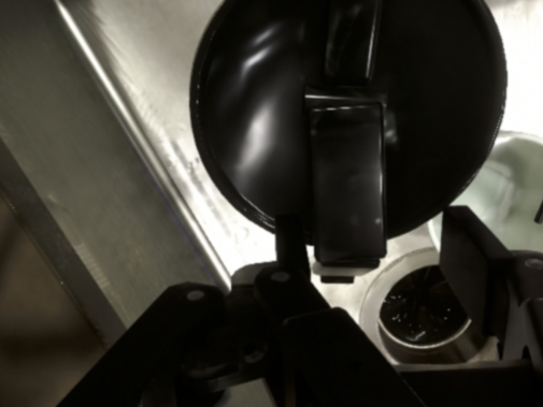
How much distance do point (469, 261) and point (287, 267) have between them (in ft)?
0.168

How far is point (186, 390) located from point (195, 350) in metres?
0.013

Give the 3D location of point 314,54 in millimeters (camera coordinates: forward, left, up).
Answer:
(170, -13, 46)

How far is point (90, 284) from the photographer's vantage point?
0.708ft

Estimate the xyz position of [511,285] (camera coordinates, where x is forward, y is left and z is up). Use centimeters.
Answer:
(11.8, -5.1, -1.7)

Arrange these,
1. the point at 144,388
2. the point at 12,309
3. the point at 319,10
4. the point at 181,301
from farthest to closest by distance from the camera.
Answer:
the point at 12,309 → the point at 319,10 → the point at 181,301 → the point at 144,388

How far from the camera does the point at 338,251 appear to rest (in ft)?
0.589

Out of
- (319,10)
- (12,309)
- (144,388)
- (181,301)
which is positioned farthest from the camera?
(12,309)

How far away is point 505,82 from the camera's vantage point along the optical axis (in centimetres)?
16.2

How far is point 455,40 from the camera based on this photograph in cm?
16.3

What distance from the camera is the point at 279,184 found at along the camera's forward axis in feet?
0.595

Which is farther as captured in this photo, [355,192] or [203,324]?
[355,192]

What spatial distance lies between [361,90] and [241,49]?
0.039 m

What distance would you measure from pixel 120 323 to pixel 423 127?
138 millimetres

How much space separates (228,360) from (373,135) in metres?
0.087

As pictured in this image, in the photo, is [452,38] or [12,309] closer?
[452,38]

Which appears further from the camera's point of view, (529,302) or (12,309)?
(12,309)

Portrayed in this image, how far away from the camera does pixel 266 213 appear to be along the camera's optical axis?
18.4 cm

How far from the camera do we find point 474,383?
0.092 meters

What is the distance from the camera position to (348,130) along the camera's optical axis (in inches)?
6.75

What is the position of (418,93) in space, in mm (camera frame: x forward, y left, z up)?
(174, -46, 34)

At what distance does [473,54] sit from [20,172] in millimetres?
163

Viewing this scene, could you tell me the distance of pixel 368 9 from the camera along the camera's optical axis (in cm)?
15.8
